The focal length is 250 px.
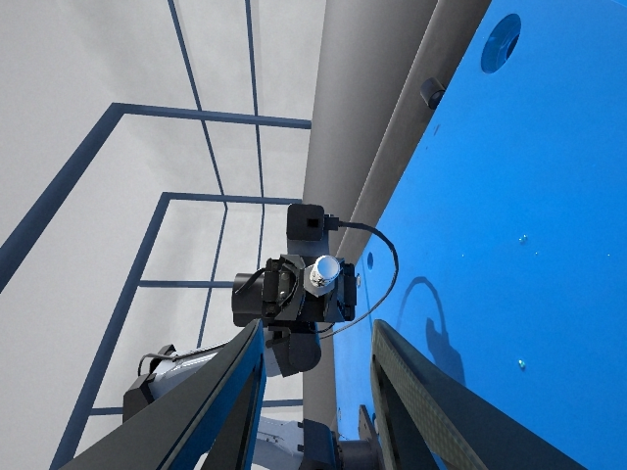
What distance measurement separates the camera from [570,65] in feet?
0.497

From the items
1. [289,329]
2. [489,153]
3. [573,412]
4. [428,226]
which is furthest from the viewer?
[289,329]

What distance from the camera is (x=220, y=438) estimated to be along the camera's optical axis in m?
0.072

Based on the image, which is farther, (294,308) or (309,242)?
(309,242)

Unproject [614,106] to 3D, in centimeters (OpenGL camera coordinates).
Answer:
(15.8, 6.8, -13.0)

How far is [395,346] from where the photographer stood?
7.4cm

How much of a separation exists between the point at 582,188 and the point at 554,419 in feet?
0.466

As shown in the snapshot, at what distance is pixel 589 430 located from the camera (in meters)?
0.135

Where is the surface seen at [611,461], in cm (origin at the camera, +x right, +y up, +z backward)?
(15.2, -11.5, -12.5)

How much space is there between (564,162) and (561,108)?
0.115 ft

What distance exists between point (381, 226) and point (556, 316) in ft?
1.064

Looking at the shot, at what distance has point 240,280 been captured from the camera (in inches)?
13.25

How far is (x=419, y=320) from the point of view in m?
0.318

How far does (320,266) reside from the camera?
151mm

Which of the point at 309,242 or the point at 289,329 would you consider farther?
the point at 289,329

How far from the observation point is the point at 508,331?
0.187 metres

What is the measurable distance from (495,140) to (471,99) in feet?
0.195
